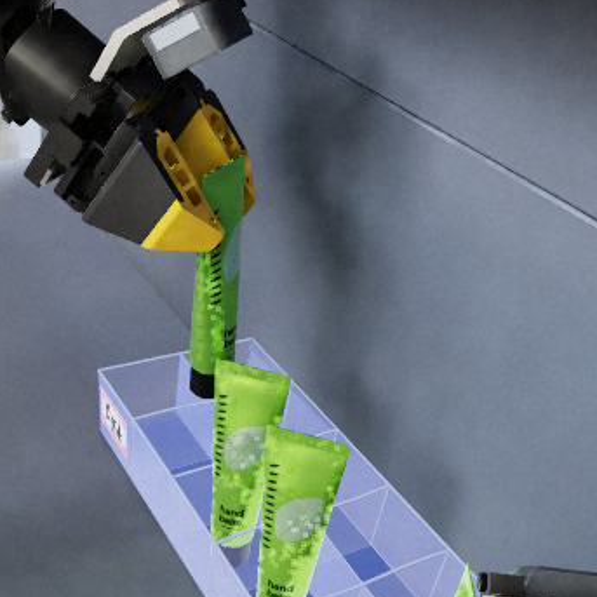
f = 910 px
What's the distance from my viewpoint to the point at (291, 86)? -> 62.4 centimeters or so.
I want to know how far the green tube @ (293, 488) is from the camera. -> Roughly 48.6 centimeters from the viewpoint.
What's the distance from my viewpoint to the point at (486, 167)? -> It's 47.6 centimeters away.
What distance separates the point at (589, 338) from the camera? -> 43.4 centimeters or so.
Estimate the distance between the camera and the point at (380, 235). -> The camera is 56.5 centimeters from the point at (380, 235).
Determine whether the point at (477, 484) or the point at (312, 89) is closer to the camera. -> It looks like the point at (477, 484) is nearer.
